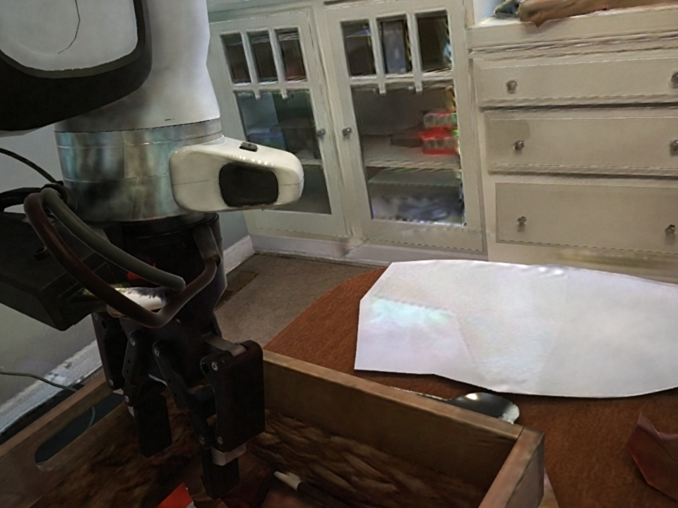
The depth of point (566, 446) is 47.9 centimeters.
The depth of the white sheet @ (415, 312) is 67.3 centimeters.
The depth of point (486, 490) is 36.6 centimeters.
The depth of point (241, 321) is 237.5 centimeters.
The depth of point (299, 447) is 46.2 centimeters.
